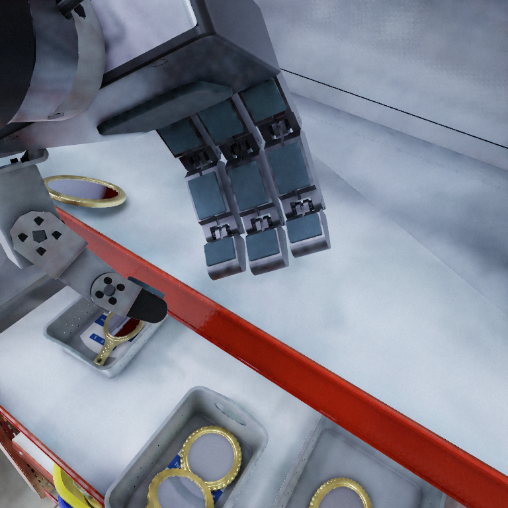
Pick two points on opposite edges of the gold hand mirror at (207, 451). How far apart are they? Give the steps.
Physical size ≈ 8.7 cm
Endpoints: (188, 436), (237, 474)
Size in pixels = √((237 - 188)² + (474 - 436)²) = 62 px
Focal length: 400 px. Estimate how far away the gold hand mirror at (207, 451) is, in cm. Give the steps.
Depth = focal length × physical size / size in pixels = 400 × 8.7 / 62 = 56.1 cm
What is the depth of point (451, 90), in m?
0.591
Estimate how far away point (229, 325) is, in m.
0.321
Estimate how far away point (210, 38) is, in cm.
11.3
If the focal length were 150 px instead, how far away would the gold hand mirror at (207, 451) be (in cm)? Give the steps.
Depth = focal length × physical size / size in pixels = 150 × 8.7 / 62 = 21.0 cm
